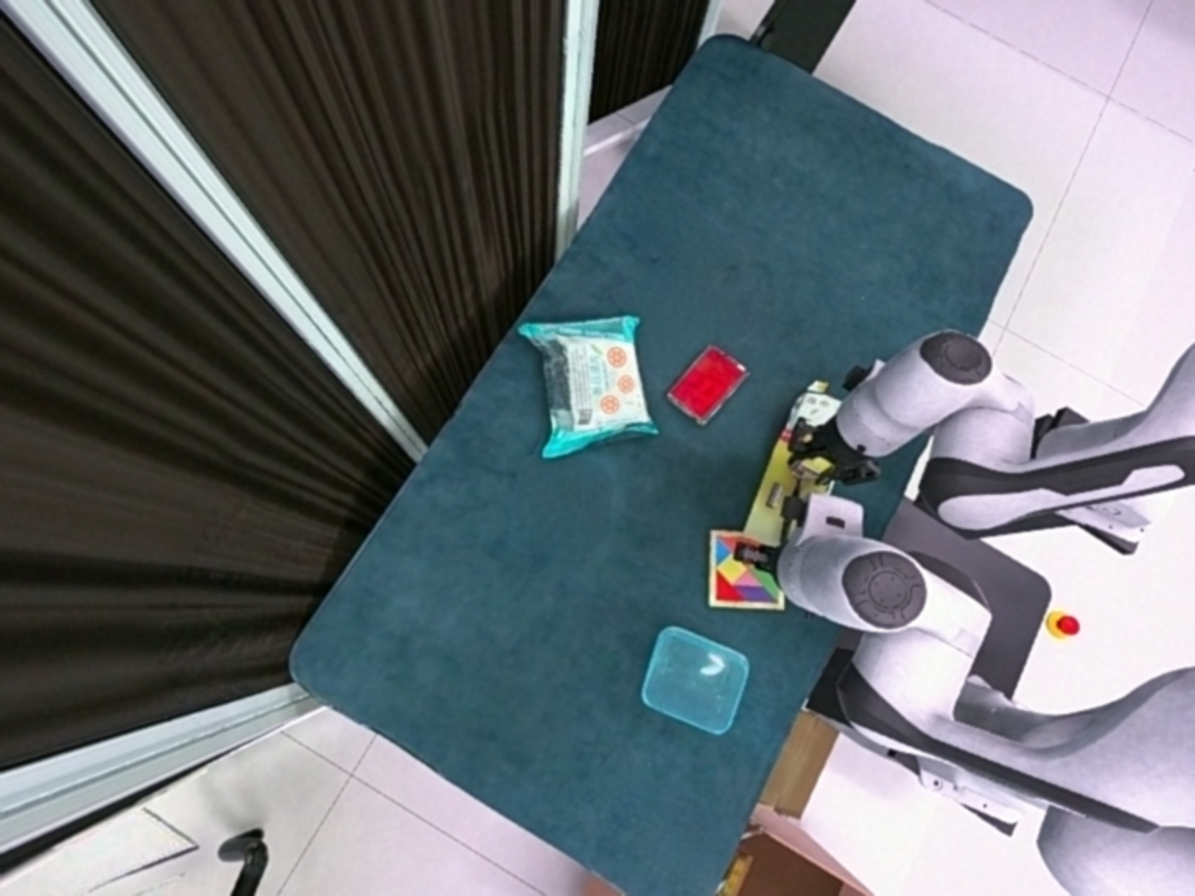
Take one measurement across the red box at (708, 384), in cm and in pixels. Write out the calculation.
Actual span ≈ 8.1 cm
Opposite edges: (689, 367), (725, 399)
Span in the image = √((725 − 689)² + (399 − 367)²) = 48 px
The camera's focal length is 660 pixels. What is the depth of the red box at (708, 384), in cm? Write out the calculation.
Depth = focal length × actual span ÷ span in the image = 660 × 8.1 ÷ 48 = 111.4 cm
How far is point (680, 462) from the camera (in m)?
1.083
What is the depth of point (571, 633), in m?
1.010
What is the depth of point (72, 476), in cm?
48.5
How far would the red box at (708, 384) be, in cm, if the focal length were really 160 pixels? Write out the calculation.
Depth = focal length × actual span ÷ span in the image = 160 × 8.1 ÷ 48 = 27.0 cm
